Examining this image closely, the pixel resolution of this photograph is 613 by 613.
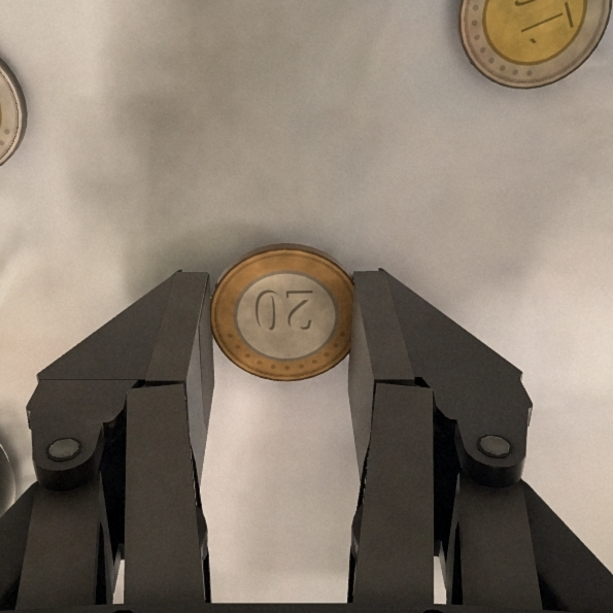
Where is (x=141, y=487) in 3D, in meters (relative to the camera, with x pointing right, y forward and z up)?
(-0.020, 0.091, -0.022)

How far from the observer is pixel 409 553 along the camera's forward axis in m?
0.083

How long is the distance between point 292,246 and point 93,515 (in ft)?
0.206

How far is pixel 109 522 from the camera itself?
0.116 meters

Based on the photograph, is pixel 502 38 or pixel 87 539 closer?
pixel 87 539

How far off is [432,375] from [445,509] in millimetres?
21

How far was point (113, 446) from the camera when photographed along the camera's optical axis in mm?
111

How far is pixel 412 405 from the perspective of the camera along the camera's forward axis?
106 mm

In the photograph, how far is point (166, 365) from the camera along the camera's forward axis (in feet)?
0.373

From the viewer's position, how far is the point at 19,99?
0.451 ft

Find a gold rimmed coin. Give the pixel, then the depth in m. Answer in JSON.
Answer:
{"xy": [302, 324], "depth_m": 0.146}

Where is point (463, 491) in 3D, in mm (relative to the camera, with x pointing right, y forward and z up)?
(20, 98, -24)

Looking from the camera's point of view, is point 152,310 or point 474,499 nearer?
point 474,499

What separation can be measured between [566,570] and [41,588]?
0.193 ft

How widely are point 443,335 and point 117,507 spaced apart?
2.28 inches

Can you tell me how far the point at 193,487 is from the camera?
0.298 feet

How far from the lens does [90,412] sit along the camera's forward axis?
4.10 inches

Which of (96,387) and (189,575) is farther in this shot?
(96,387)
